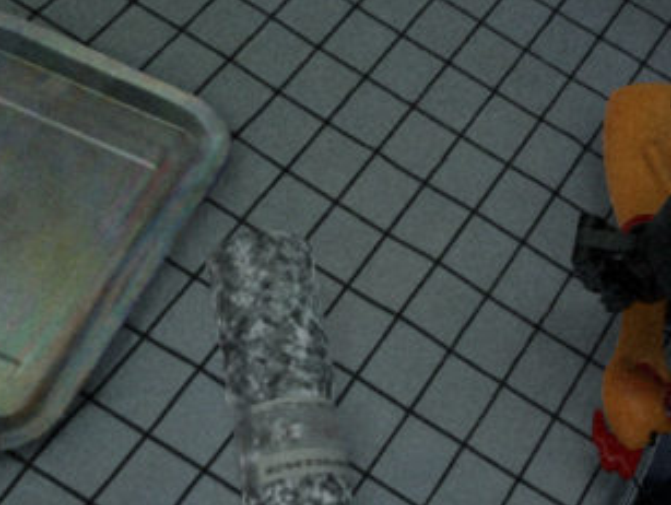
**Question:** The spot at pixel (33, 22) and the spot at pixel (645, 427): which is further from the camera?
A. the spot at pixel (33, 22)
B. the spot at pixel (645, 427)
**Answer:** A.

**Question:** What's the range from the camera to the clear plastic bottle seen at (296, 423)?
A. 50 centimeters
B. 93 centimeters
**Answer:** A.

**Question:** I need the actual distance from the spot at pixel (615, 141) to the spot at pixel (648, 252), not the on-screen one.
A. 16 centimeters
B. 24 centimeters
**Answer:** A.

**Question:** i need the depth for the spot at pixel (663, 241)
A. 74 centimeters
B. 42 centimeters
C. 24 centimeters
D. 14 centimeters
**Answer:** B.

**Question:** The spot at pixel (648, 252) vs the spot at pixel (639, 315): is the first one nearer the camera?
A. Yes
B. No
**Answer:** A.

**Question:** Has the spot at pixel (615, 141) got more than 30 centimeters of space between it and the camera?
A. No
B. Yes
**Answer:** B.

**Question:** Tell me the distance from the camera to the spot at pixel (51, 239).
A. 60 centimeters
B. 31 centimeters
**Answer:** A.

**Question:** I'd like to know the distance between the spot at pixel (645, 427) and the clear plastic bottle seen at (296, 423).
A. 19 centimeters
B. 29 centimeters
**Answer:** A.

